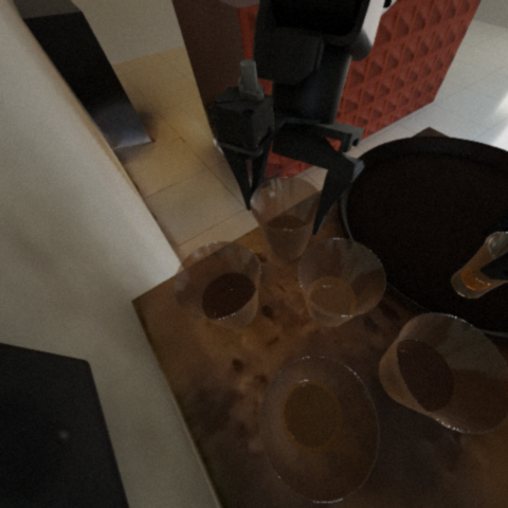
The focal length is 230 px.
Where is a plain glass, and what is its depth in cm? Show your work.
Location: (214, 274)
Opposite edges: (207, 320), (233, 242)
Apparent size = √((233 - 207)² + (320 - 242)²) = 82 px
Physical size ≈ 8.3 cm
Depth = focal length · physical size / apparent size = 230 · 8.3 / 82 = 23.3 cm
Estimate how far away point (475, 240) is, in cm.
32.2
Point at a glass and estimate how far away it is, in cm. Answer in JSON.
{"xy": [312, 396], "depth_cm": 21.5}
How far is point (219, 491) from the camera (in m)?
0.20
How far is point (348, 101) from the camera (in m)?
1.76
